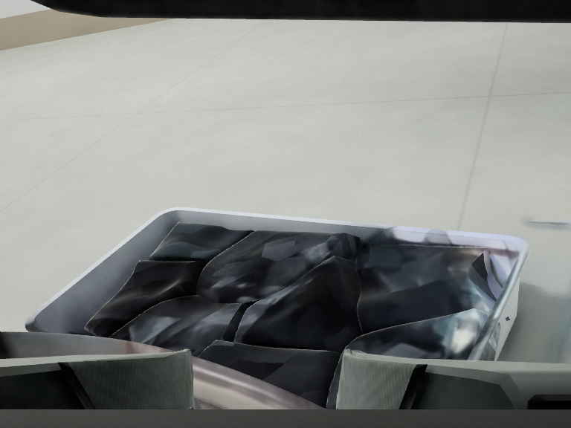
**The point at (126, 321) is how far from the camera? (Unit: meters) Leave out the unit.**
0.502

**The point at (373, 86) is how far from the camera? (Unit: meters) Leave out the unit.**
1.031

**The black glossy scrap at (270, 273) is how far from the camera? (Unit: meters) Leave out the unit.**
0.519

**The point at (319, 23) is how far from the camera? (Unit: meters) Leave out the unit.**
1.495

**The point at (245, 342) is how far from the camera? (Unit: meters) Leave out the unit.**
0.453

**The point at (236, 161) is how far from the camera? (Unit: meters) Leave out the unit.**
0.862

